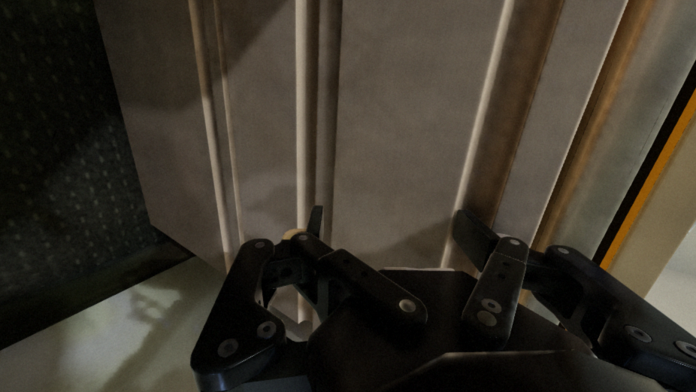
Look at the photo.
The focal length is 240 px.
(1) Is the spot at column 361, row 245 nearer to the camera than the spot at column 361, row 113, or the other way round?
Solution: The spot at column 361, row 113
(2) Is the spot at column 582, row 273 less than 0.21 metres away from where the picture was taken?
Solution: Yes
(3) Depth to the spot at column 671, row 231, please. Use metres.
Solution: 0.13 metres
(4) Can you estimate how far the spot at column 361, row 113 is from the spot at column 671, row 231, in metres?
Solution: 0.18 metres
